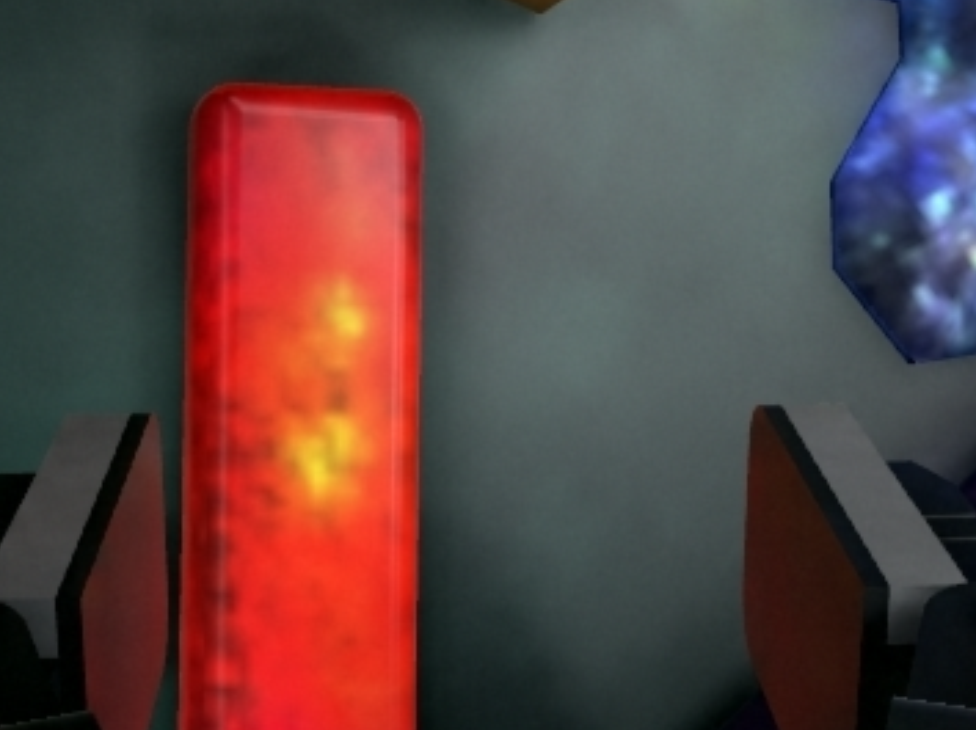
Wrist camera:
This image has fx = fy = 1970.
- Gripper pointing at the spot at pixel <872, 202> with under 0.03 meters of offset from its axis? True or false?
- False.
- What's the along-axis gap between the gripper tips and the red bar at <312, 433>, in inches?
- Approx. 1.9 inches.
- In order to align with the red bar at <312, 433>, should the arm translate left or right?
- Left.
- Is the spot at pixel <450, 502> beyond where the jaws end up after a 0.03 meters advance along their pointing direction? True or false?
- True.
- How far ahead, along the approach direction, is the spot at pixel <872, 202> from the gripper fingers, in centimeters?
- Approx. 7.2 centimeters.
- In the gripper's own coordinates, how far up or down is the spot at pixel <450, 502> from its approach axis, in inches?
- Down: 0.8 inches.
